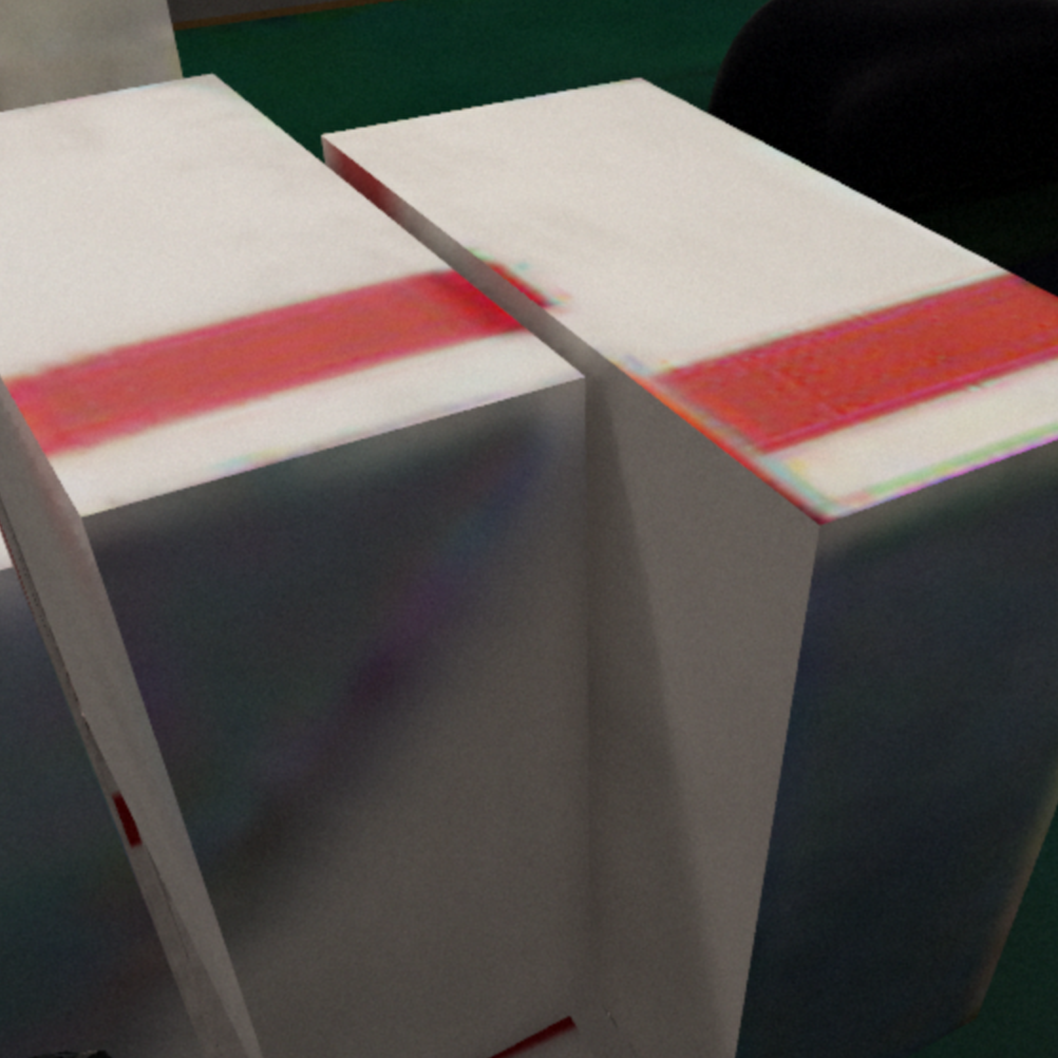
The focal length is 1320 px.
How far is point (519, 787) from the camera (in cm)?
20.3
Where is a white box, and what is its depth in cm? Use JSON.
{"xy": [232, 472], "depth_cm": 14.6}
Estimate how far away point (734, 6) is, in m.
1.171
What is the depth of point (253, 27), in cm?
113.7
